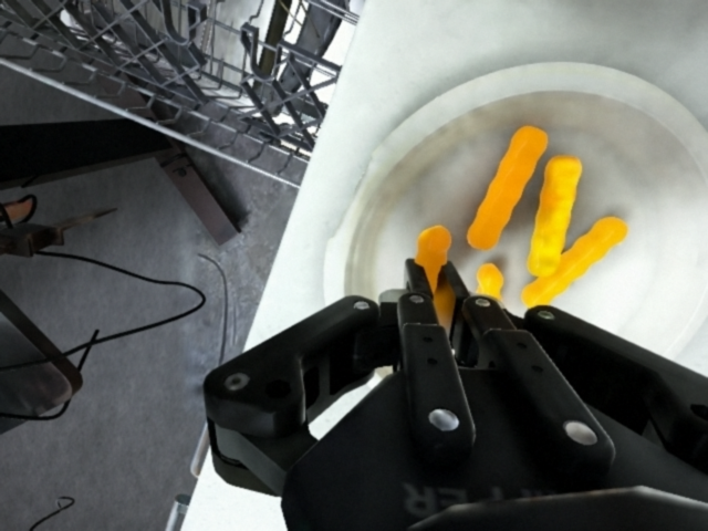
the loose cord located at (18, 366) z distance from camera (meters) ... 0.367
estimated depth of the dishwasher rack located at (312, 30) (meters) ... 0.432
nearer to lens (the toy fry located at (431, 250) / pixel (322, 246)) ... toy fry located at (431, 250)
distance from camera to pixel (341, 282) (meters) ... 0.172
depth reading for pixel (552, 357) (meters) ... 0.121
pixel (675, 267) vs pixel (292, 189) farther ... pixel (292, 189)
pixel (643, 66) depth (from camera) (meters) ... 0.153
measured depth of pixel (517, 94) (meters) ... 0.141
